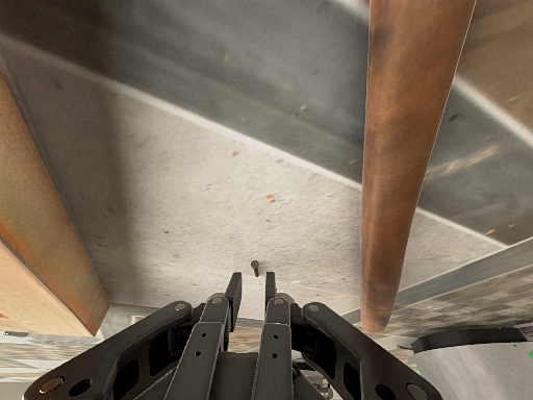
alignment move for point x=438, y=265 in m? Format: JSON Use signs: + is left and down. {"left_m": -0.151, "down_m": -0.011}
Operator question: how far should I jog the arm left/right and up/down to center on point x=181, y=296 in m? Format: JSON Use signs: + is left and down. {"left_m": 0.082, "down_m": 0.042}
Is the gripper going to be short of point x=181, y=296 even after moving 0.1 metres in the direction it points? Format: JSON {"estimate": false}
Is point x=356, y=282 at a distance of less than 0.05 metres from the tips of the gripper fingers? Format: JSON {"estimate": false}
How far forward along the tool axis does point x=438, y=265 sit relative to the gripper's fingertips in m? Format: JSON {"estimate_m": 0.013}
